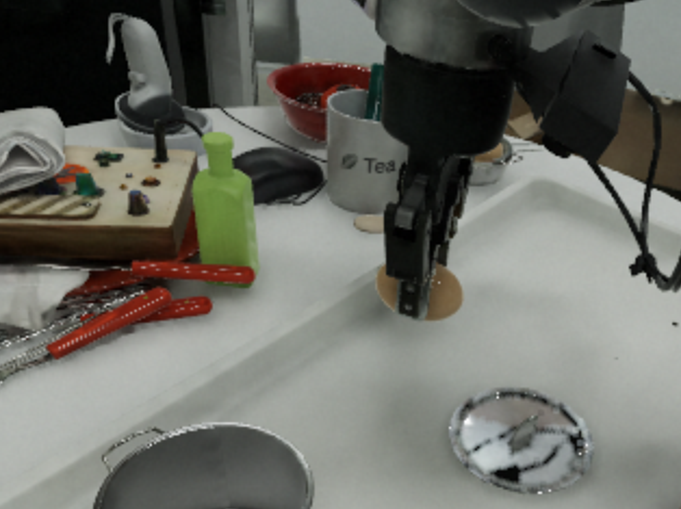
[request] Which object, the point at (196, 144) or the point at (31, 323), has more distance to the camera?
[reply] That's the point at (196, 144).
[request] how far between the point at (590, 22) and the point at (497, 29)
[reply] My estimate is 1.059 meters.
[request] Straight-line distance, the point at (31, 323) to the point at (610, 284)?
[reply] I'd say 0.471 meters.
